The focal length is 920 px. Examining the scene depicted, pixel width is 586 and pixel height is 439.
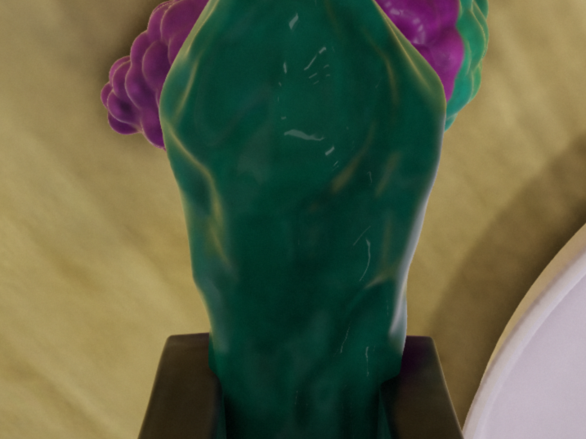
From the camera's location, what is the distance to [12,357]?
24.3 cm

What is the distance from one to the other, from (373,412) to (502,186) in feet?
0.415

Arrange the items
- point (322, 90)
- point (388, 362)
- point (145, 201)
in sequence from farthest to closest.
point (145, 201) → point (388, 362) → point (322, 90)

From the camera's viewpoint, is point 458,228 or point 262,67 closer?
point 262,67

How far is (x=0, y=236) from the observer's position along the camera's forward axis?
221 mm

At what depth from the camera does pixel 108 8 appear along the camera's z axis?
189 mm

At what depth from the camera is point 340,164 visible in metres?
0.072

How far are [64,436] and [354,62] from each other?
21.1cm

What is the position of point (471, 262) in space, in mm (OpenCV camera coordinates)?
(43, 10, 224)

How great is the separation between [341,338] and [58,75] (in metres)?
0.128

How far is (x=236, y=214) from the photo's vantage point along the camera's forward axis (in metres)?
0.076

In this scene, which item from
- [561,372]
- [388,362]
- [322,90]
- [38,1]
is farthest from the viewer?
[561,372]

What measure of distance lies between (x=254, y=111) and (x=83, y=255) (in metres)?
0.159

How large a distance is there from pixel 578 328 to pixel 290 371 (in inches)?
6.24

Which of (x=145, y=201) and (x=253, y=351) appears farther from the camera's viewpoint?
(x=145, y=201)

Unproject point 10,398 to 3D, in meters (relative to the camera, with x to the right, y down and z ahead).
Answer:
(-0.076, 0.049, 0.251)

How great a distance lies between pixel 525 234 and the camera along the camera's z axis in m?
0.219

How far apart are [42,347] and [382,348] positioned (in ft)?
0.549

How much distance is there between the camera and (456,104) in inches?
6.01

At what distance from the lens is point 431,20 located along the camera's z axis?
0.476 ft

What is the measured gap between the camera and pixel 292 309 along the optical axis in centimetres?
8.5

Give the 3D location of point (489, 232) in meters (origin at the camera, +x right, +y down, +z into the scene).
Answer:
(0.047, 0.003, 0.219)

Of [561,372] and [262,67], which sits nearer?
[262,67]
